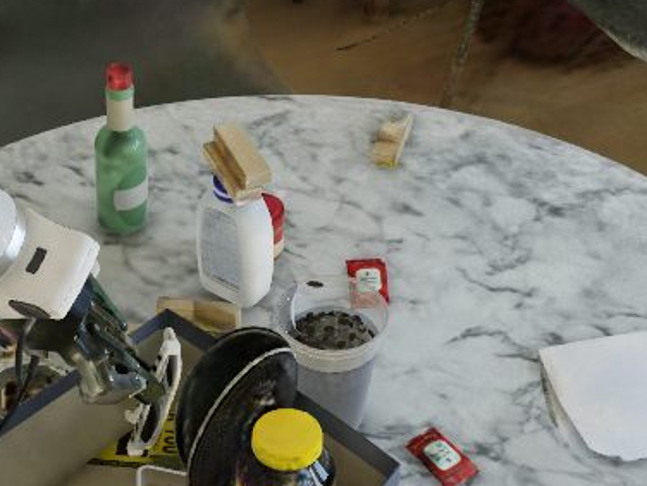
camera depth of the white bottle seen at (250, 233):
2.43 m
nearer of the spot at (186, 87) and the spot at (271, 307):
the spot at (271, 307)
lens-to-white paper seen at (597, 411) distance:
2.40 m
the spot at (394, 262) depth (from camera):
2.55 m
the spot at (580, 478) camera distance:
2.35 m
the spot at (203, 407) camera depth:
2.29 m
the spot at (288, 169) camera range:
2.65 m
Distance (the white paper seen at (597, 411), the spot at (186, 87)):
1.00 m
